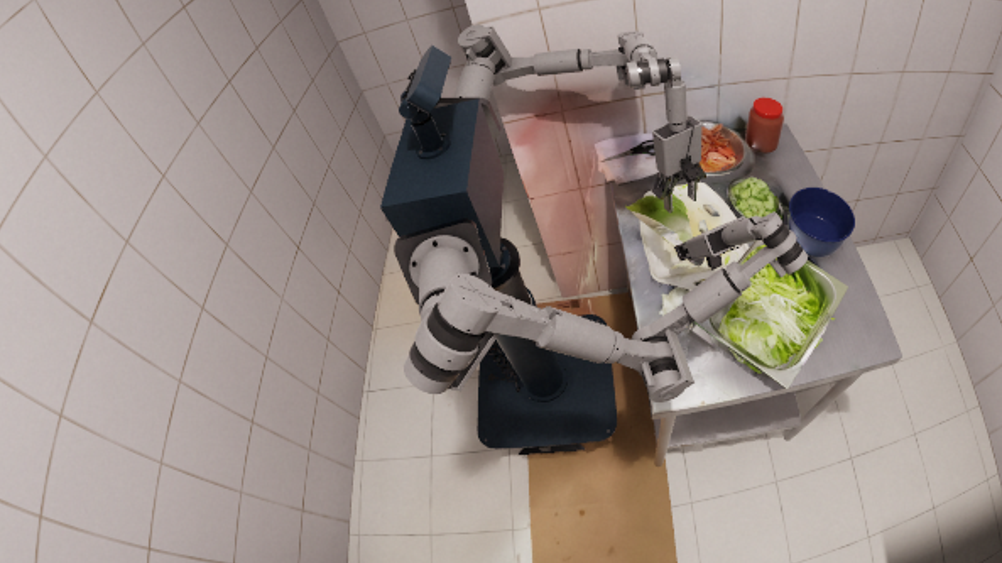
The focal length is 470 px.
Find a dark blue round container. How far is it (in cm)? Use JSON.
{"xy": [822, 225], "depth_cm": 119.0}
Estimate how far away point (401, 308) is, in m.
2.37
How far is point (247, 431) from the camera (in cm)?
128.8
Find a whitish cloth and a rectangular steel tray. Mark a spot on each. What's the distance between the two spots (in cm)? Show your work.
Whitish cloth: at (637, 169), depth ≈ 140.8 cm
Rectangular steel tray: at (805, 279), depth ≈ 105.5 cm
Offset in the image plane ≈ 50.5 cm
Depth offset = 140.8 - 105.5 = 35.3 cm
Distance = √(offset in the image plane² + depth offset²) = √(50.5² + 35.3²) = 61.6 cm
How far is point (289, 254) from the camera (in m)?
1.68
